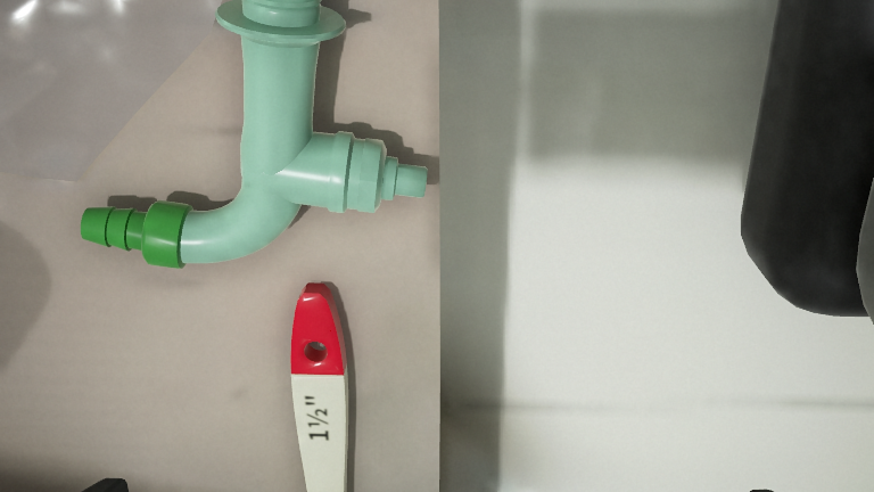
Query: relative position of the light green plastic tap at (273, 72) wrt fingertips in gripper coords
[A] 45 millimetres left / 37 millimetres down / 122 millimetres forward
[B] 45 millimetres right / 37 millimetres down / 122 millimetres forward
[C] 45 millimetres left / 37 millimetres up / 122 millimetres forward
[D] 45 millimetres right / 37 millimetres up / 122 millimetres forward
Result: [C] 45 millimetres left / 37 millimetres up / 122 millimetres forward
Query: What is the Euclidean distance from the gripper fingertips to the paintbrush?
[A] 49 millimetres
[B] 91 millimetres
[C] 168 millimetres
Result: [C] 168 millimetres
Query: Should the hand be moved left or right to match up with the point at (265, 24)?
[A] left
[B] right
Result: [A] left
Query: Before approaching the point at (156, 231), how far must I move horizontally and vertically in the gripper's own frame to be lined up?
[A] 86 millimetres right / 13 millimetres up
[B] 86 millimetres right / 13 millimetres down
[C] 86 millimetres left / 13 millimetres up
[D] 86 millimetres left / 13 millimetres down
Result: [D] 86 millimetres left / 13 millimetres down
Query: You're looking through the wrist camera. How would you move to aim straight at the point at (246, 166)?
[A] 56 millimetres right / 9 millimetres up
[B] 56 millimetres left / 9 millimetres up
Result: [B] 56 millimetres left / 9 millimetres up
